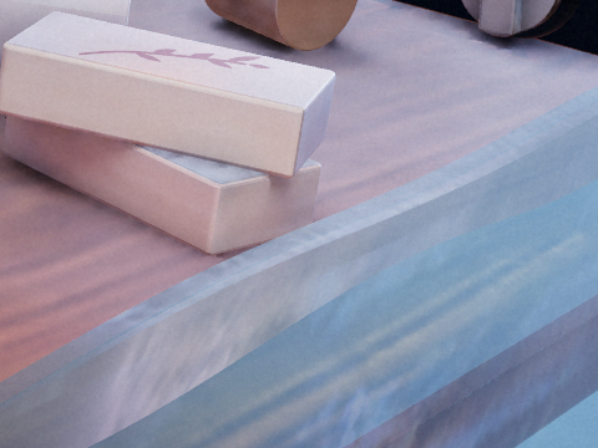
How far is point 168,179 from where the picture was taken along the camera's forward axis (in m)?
0.417

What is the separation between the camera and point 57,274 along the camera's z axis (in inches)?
15.51

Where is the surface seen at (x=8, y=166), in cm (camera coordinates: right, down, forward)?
(-5.9, -1.2, 44.3)

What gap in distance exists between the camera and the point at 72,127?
0.423m

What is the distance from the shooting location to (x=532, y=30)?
0.600 meters

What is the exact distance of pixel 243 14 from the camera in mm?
556

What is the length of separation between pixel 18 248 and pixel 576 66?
0.226m

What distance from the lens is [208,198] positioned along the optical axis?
410 millimetres

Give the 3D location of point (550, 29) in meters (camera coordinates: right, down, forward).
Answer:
(0.068, -0.053, 0.599)

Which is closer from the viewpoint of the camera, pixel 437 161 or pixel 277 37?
pixel 437 161

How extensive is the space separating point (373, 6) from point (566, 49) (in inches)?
2.16

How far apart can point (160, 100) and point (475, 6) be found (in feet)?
0.653

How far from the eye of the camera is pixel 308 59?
21.72 inches

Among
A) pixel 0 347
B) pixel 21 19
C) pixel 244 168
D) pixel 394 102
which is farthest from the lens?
pixel 394 102

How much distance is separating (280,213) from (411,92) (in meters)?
0.122

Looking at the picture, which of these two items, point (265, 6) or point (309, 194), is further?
point (265, 6)

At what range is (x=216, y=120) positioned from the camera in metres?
0.416

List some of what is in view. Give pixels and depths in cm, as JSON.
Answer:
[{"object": "wooden block", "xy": [86, 84], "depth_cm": 41.9}]
